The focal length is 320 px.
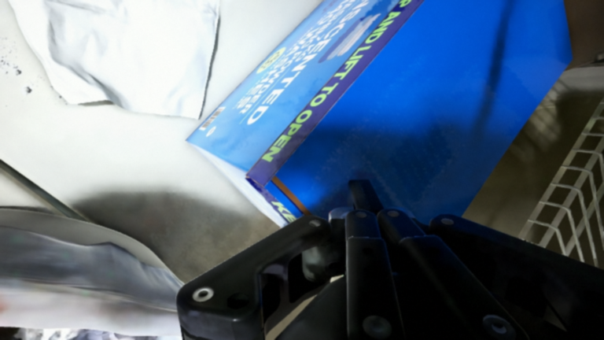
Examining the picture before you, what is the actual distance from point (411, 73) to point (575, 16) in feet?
0.65

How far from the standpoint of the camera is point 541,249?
99 millimetres

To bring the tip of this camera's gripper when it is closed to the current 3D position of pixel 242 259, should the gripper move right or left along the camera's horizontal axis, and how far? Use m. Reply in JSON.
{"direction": "left", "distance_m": 0.047}

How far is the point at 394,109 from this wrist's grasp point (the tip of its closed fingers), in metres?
0.07

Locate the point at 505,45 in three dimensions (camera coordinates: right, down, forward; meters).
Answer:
(0.160, -0.098, 0.251)

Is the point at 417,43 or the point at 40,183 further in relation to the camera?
the point at 40,183

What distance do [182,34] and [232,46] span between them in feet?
0.22

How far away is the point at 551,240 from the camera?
607 mm

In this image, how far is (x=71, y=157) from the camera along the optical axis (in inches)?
14.20

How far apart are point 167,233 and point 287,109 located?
280 millimetres

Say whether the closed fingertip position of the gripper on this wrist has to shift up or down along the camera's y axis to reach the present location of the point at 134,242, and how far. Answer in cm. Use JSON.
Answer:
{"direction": "down", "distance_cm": 7.1}

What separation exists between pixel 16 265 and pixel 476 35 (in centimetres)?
31.5

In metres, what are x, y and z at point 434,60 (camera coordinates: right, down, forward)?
(0.090, -0.074, 0.216)

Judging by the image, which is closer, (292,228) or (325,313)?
(325,313)

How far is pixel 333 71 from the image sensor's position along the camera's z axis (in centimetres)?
24.5

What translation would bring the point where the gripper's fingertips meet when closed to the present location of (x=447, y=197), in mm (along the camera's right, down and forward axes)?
(85, 7, 84)

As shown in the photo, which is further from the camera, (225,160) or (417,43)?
(225,160)

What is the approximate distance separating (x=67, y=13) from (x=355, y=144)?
33.7 cm

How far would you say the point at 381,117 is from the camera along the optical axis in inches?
7.95

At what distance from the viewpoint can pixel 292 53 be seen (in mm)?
358

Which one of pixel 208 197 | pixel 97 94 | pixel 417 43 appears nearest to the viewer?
pixel 417 43

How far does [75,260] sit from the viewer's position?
18.6 cm

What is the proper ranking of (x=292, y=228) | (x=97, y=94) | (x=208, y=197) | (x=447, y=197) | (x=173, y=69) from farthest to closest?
(x=208, y=197)
(x=173, y=69)
(x=97, y=94)
(x=447, y=197)
(x=292, y=228)

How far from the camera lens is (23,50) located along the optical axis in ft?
1.06

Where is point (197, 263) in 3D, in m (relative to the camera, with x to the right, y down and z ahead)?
(-0.151, 0.134, 0.460)

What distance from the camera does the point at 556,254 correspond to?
97mm

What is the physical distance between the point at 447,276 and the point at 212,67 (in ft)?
1.33
